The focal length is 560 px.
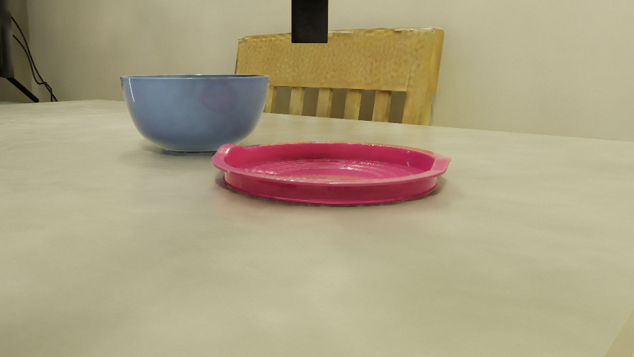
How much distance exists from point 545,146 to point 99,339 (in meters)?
0.539

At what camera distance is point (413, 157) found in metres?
0.460

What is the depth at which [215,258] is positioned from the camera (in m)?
0.255

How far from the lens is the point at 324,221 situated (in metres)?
0.317

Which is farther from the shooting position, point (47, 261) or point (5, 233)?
point (5, 233)

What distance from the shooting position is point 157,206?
1.120 ft

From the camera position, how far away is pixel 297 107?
39.96 inches

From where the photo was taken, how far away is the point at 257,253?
10.34 inches

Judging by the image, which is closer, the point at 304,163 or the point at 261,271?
the point at 261,271

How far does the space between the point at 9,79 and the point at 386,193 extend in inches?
66.99

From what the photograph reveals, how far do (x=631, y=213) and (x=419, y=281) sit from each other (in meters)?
0.184

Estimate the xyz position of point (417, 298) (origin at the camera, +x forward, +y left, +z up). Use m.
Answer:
(0.218, -0.037, -0.045)

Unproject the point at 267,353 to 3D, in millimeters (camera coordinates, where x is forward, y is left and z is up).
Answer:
(174, 15, -54)

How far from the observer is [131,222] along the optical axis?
307 millimetres

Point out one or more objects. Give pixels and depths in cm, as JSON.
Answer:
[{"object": "blue bowl", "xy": [218, 119], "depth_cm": 50.7}, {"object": "pink plate", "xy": [304, 181], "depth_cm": 33.9}]

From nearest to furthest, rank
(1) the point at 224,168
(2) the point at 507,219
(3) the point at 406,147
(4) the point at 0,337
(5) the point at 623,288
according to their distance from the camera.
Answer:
(4) the point at 0,337 → (5) the point at 623,288 → (2) the point at 507,219 → (1) the point at 224,168 → (3) the point at 406,147

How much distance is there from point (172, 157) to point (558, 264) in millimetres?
359

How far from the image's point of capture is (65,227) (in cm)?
29.5
